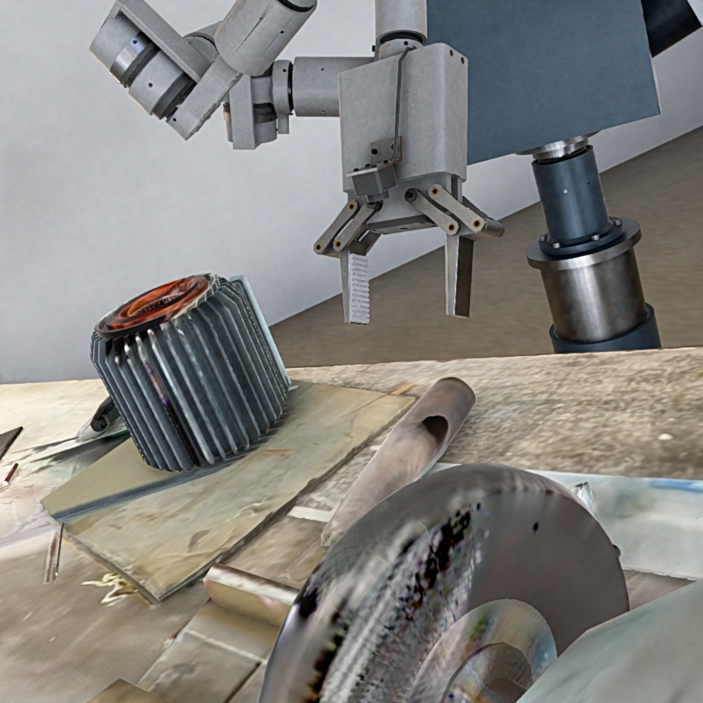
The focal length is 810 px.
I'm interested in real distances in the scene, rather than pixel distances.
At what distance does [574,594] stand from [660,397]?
0.36 m

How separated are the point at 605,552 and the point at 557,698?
9.8cm

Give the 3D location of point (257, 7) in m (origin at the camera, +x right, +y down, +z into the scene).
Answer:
(-0.079, -0.290, 0.680)

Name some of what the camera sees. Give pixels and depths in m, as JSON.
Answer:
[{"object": "grey finned motor stator", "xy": [233, 384], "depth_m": 0.732}, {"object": "stained flat board", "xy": [146, 511], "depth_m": 0.707}]

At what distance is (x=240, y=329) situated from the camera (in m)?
0.75

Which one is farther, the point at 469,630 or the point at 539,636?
the point at 539,636

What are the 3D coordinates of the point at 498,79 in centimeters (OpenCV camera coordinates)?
(18.7, -34.7, 102.9)

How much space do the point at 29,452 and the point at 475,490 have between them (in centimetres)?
82.3

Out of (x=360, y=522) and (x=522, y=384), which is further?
(x=522, y=384)

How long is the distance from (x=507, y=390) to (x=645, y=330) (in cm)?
54.7

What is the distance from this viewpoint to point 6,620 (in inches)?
24.95

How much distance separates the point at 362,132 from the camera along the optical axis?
61.9cm

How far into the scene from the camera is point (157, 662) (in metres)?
0.50

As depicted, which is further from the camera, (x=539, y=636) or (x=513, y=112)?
(x=513, y=112)

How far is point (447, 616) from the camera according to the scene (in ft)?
0.81

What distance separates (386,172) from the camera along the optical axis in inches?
22.84

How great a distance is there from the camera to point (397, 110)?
590 mm

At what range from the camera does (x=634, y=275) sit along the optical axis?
1.14 meters
